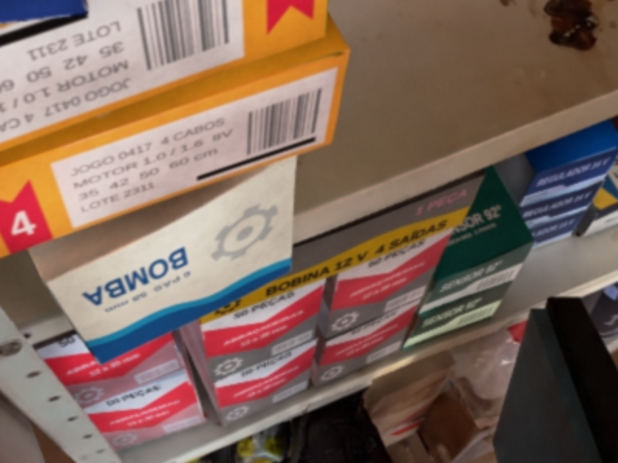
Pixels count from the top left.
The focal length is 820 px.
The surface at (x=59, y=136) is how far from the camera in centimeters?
26.5 cm
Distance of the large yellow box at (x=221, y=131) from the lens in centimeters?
29.4 cm
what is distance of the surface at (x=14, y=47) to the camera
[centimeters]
22.7 cm
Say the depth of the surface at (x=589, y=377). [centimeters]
9.8 cm
